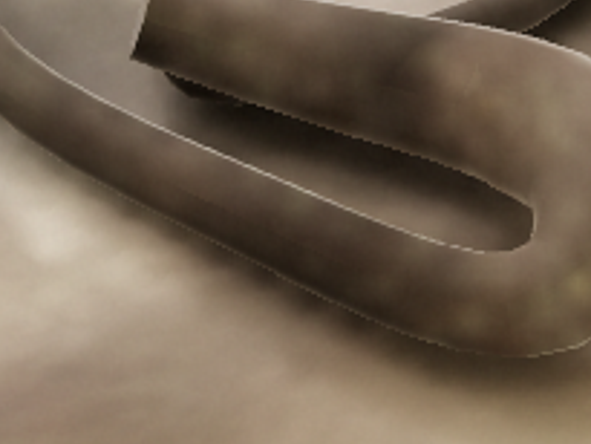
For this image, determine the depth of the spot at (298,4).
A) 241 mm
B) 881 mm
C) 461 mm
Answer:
B
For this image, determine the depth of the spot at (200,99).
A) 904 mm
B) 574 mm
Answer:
A
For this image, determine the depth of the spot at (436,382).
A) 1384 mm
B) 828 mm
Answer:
B
